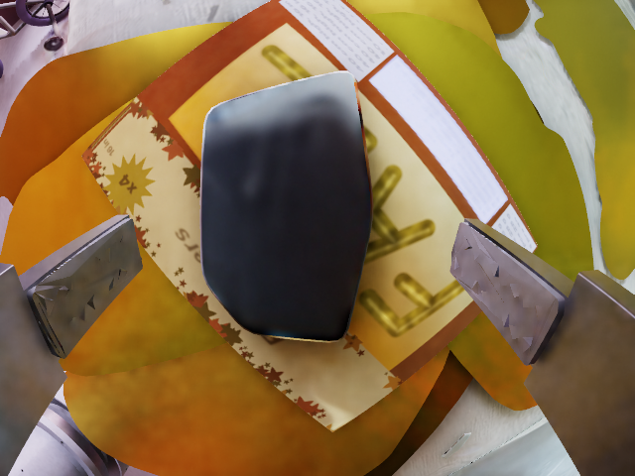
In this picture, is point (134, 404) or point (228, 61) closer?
point (228, 61)

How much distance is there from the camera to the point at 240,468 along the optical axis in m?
0.15

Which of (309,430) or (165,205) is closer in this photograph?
(165,205)

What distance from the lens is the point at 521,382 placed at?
0.488 feet

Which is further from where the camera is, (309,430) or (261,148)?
(309,430)

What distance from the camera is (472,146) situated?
0.13m

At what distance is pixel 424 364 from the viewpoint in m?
0.14

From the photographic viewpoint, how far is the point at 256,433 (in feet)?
0.47

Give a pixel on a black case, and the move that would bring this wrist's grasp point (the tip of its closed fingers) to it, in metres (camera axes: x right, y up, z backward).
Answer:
(252, 180), offset (-0.019, 0.023, -0.035)

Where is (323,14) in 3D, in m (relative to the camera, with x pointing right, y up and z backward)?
(0.003, 0.112, -0.116)

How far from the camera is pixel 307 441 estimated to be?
0.477 feet

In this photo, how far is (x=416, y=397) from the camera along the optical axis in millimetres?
146

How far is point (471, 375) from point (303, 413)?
0.10 meters

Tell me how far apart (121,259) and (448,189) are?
0.13 metres

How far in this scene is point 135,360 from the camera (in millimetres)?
132

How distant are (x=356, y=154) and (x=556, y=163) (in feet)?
0.45

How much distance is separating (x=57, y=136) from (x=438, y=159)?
218mm

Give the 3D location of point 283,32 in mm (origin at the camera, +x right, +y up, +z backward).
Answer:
(-17, 100, -117)
